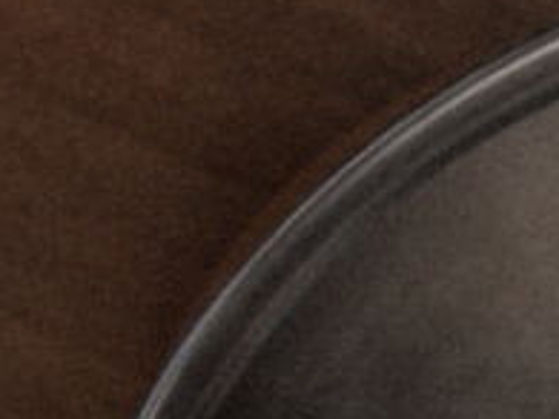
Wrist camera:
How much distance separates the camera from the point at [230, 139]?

12.4 cm

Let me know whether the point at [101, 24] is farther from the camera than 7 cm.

yes

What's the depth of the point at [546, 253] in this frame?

10.7 cm

